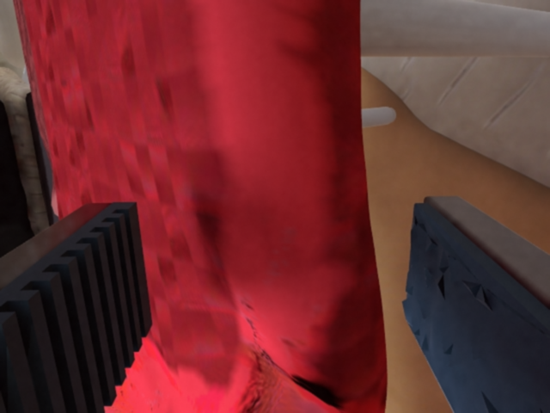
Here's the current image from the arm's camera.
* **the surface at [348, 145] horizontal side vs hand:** right
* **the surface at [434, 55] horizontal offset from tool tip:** 114 mm to the right
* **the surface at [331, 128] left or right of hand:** right
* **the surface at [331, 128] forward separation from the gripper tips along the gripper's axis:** 6 mm
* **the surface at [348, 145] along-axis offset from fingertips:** 9 mm
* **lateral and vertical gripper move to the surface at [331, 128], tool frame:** 10 mm to the right, 23 mm up
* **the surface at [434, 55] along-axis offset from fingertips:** 255 mm
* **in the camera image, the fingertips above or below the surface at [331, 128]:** below
